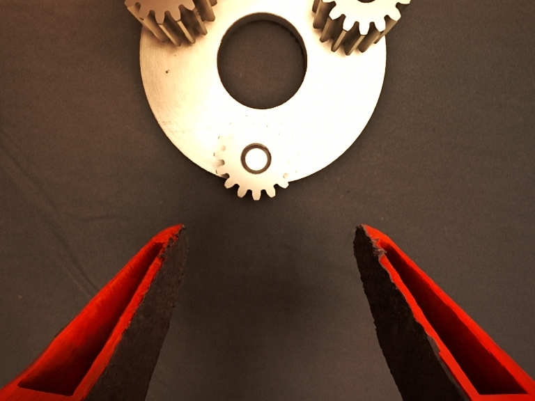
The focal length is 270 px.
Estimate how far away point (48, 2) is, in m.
0.153
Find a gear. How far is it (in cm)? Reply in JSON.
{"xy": [276, 170], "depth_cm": 13.3}
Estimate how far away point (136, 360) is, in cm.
6.0
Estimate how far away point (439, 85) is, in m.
0.158
